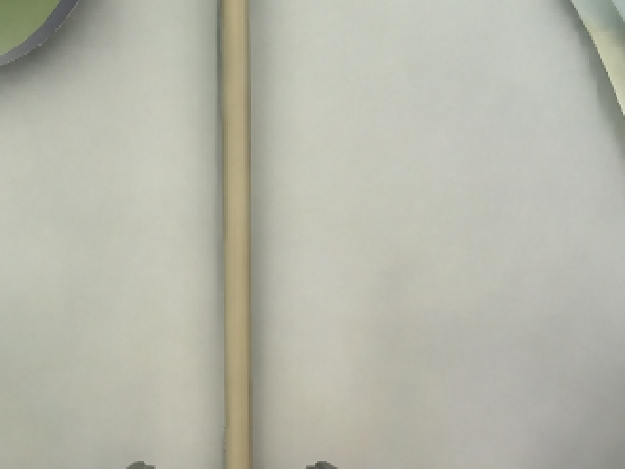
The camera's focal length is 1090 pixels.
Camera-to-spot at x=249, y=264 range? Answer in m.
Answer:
0.192
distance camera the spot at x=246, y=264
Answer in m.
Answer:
0.191
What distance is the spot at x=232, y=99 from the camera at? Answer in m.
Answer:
0.186
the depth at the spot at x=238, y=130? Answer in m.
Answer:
0.187
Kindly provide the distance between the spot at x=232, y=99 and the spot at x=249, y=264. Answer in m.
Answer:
0.029
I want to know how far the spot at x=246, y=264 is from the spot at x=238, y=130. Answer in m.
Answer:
0.024
